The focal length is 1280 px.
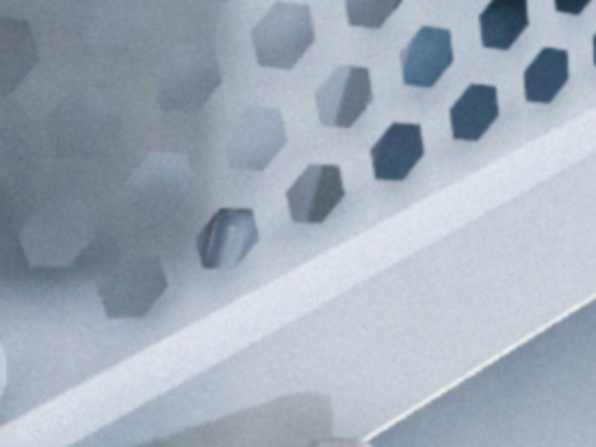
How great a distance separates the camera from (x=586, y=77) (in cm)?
10.1

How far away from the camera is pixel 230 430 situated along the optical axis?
0.093 meters

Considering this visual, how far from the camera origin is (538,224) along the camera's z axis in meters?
0.103

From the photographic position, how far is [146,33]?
0.078 meters

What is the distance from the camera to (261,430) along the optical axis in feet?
0.311

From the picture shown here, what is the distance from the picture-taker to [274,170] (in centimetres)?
8.7

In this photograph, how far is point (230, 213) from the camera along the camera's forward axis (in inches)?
25.44

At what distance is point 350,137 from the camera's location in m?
0.090

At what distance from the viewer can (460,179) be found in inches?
3.84
